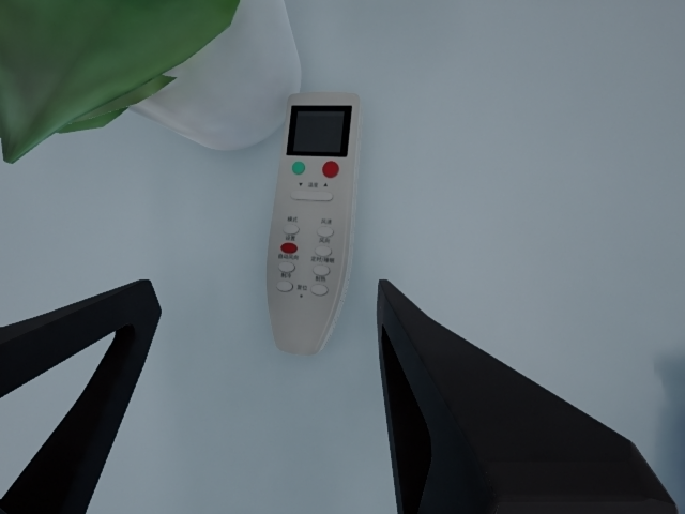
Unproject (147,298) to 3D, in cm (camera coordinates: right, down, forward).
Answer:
(-6.0, 1.3, 10.7)

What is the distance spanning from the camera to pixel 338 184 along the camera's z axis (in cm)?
16.7

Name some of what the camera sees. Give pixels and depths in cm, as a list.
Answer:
- white remote control (294, 239): 16.9 cm

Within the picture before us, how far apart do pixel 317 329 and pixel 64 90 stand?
122 millimetres

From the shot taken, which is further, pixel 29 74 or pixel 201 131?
pixel 201 131

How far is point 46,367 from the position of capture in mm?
73

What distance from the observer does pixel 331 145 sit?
0.169 metres

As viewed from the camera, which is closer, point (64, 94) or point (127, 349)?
point (64, 94)

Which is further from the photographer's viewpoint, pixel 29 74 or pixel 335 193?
pixel 335 193

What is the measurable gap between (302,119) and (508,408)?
161 millimetres

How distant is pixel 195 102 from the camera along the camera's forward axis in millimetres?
138

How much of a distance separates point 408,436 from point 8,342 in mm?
86

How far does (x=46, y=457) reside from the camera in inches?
3.27

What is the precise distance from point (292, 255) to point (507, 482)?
0.141m

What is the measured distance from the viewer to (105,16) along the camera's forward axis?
0.084 m

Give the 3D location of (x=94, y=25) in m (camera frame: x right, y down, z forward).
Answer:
(-0.059, -0.055, 0.082)

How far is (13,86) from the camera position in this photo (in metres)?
0.070

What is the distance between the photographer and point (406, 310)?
8.1 cm
